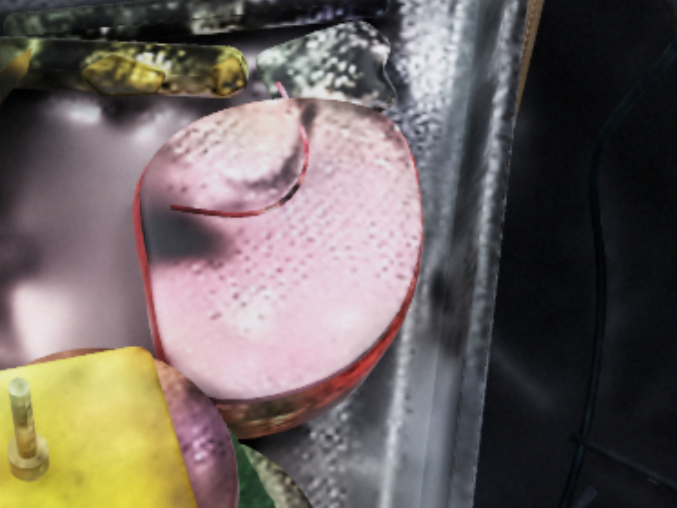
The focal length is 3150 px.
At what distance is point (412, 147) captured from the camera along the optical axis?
103.3 cm

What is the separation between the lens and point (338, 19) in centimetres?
105.1

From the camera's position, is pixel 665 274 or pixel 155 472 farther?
pixel 665 274

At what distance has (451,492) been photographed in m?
0.951

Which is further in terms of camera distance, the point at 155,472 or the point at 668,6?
the point at 668,6

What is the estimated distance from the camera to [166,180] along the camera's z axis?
3.237 ft

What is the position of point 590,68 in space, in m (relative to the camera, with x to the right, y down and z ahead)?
(0.148, -0.109, 1.856)

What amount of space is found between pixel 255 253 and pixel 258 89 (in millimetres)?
90

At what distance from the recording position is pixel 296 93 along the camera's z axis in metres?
1.028

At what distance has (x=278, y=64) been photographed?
1.034 meters

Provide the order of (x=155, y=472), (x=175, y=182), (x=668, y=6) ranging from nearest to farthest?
(x=155, y=472)
(x=175, y=182)
(x=668, y=6)

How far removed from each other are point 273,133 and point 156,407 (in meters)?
0.114

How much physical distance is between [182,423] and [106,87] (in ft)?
0.456

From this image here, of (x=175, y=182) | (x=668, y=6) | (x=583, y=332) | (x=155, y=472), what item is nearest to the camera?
(x=155, y=472)

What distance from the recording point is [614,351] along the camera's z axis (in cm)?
175.8

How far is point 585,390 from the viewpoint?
1.745 m

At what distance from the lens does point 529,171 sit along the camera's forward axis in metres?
1.818

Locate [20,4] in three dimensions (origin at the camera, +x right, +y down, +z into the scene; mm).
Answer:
(-107, -84, 1060)

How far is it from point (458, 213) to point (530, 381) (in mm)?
737

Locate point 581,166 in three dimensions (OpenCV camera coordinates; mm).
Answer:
(140, -51, 1821)

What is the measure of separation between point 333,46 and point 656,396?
74.2 cm

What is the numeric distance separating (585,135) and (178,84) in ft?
2.717
